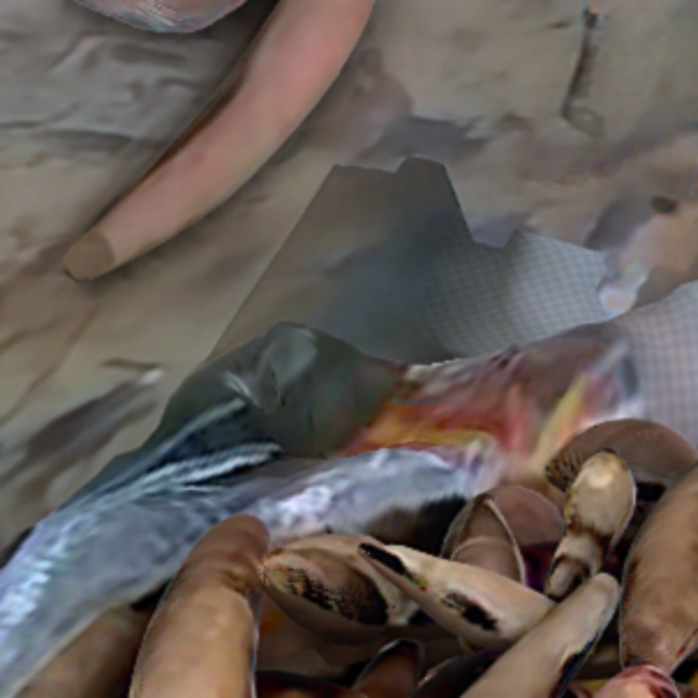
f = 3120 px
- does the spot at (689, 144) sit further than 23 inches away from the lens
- yes
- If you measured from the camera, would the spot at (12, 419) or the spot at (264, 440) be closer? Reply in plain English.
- Between the spot at (264, 440) and the spot at (12, 419), the nearer to the camera turns out to be the spot at (264, 440).
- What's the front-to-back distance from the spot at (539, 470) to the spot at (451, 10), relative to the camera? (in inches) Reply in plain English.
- The offset in depth of the spot at (451, 10) relative to the spot at (539, 470) is 8.3 inches.
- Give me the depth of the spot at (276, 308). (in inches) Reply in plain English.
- The estimated depth of the spot at (276, 308) from the camera is 37.8 inches.
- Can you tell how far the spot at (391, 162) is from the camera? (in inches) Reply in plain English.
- The spot at (391, 162) lies at roughly 39.0 inches from the camera.
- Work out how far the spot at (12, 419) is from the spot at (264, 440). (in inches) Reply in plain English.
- The vector from the spot at (12, 419) to the spot at (264, 440) has a length of 7.0 inches.
